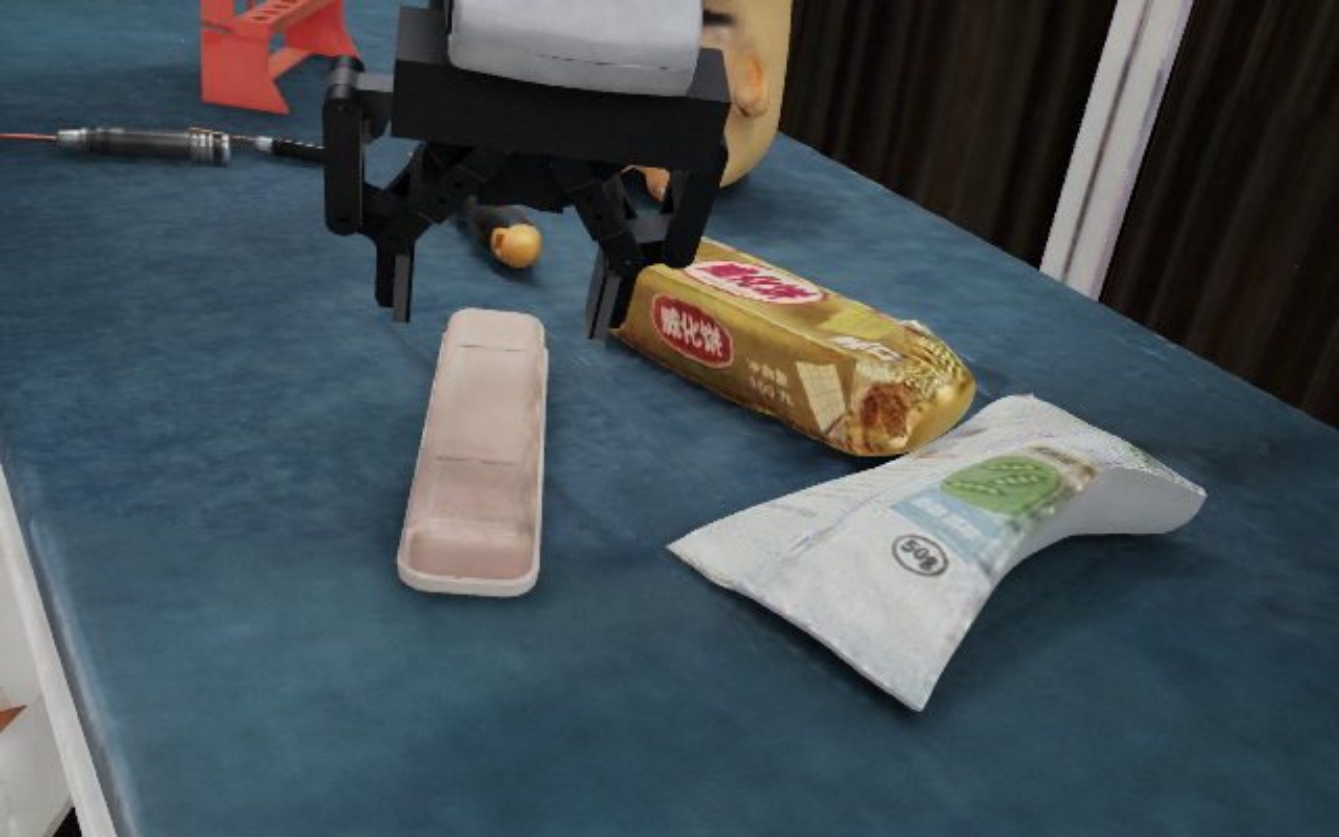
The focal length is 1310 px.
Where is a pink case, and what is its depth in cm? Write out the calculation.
Position in the image: (480, 461)
Opposite edges: (425, 439), (539, 449)
Size in pixels = sqrt((539 - 425)^2 + (449 - 439)^2) = 114 px
Physical size ≈ 4.3 cm
Distance from the camera = focal length * physical size / size in pixels = 1310 * 4.3 / 114 = 49.4 cm
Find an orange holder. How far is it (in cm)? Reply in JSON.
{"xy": [247, 84], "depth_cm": 88.9}
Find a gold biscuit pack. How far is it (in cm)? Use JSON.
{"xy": [871, 358], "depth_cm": 54.9}
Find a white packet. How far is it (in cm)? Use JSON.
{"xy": [892, 599], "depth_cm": 44.5}
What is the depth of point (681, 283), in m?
0.60
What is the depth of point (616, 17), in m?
0.33
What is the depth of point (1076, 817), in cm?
39.4
